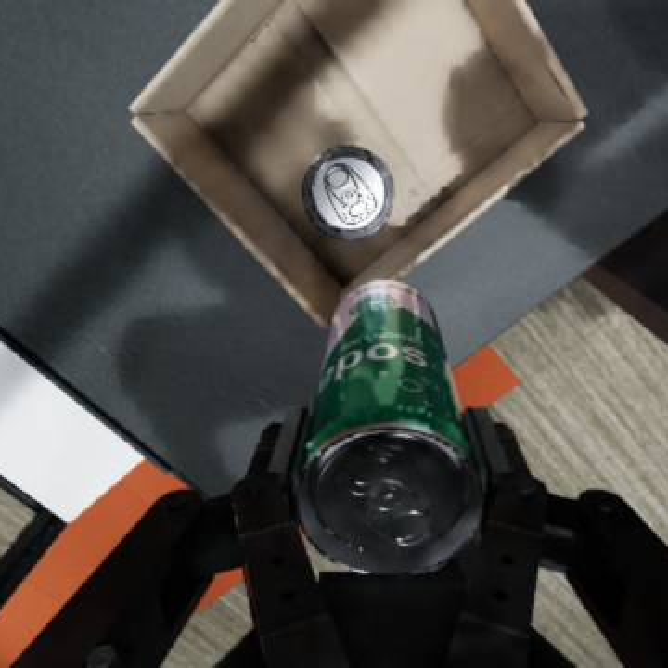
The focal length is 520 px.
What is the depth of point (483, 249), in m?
0.440
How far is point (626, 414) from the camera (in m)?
1.300
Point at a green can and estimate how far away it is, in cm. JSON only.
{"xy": [373, 435], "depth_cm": 13.8}
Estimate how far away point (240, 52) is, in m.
0.381
